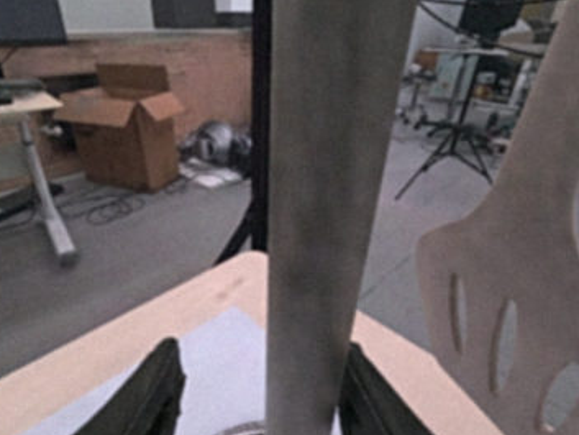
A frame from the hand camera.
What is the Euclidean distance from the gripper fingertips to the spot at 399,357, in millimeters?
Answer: 252 mm.
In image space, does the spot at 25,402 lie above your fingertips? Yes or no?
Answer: No.
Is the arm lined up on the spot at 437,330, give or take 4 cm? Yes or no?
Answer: No.
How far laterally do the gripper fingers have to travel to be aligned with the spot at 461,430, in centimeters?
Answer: Right 14.7 cm.
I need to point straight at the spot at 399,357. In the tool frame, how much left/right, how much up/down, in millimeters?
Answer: Right 124 mm / down 170 mm.
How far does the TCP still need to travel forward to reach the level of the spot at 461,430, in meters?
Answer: 0.076 m.
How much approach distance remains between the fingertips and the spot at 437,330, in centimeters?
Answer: 4.3 cm.
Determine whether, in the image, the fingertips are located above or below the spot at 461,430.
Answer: Above.
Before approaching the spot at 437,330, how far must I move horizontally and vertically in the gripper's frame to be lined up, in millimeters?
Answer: Right 79 mm / down 34 mm.
